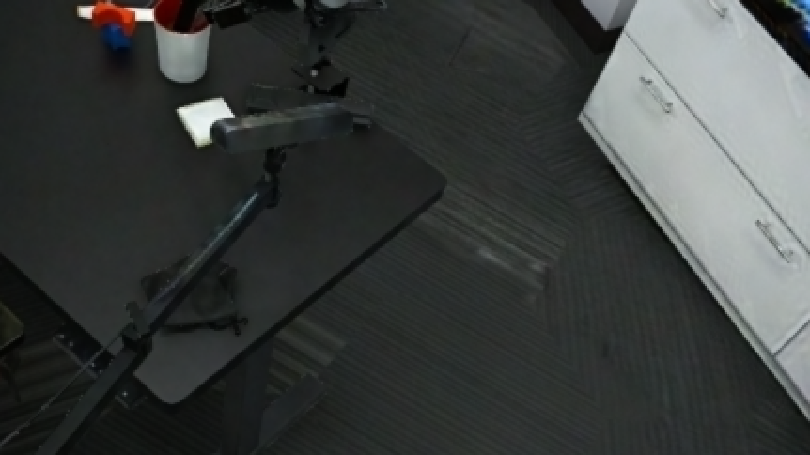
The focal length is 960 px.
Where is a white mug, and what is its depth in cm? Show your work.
Pixel: (183, 47)
Edges: (158, 41), (208, 41)
Size in pixels = 208 − 158 = 50 px
True size ≈ 7.6 cm
Distance = focal length × true size / size in pixels = 960 × 7.6 / 50 = 145.9 cm
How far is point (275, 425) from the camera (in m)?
2.113
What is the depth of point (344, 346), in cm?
234.6
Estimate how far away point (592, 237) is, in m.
2.702
